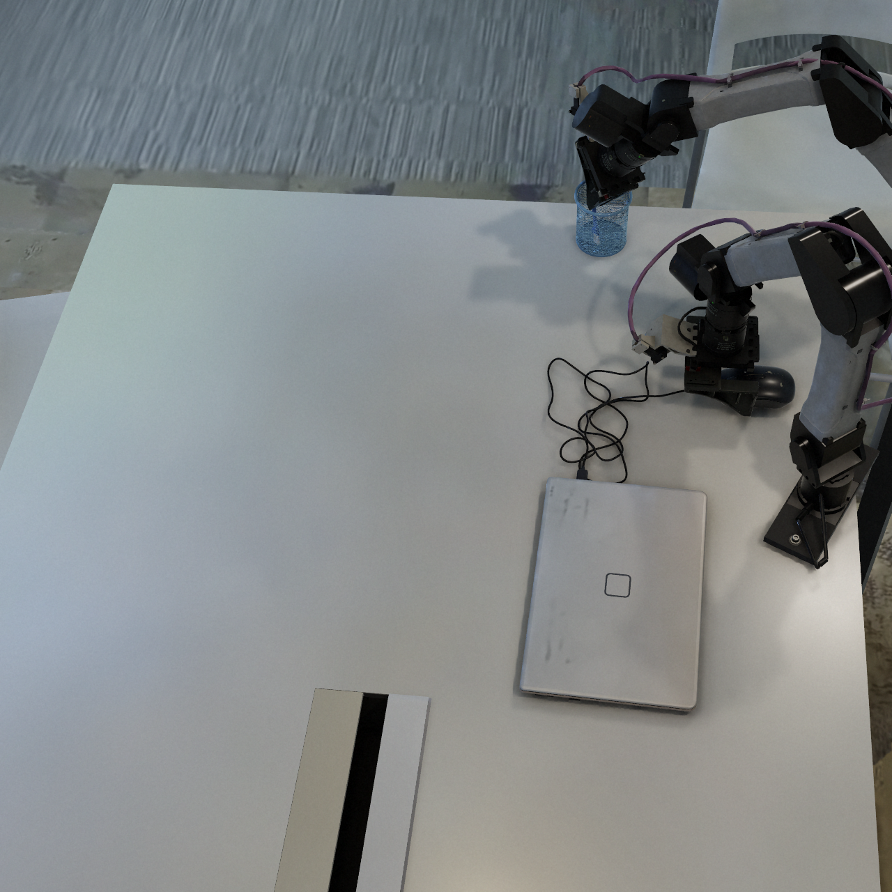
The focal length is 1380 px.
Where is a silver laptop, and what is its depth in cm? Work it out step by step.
Location: (591, 545)
Edges: (533, 585), (702, 601)
Size in the image = √((702 − 533)² + (601 − 585)²) = 170 px
Physical size ≈ 21.8 cm
Depth = focal length × physical size / size in the image = 1380 × 21.8 / 170 = 177.0 cm
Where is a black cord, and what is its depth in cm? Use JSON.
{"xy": [585, 454], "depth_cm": 192.9}
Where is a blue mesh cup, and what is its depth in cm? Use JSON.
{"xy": [610, 233], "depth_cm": 213.6}
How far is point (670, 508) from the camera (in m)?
1.86
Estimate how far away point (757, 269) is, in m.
1.71
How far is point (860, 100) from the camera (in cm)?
179.8
